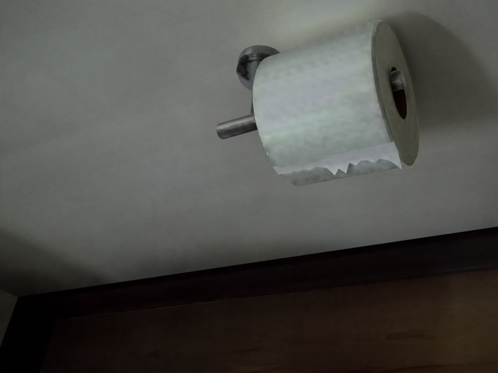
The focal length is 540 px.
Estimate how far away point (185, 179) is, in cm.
71.7
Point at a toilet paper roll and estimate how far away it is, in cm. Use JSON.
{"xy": [325, 119], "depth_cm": 41.5}
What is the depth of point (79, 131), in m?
0.645
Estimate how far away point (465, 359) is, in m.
0.797
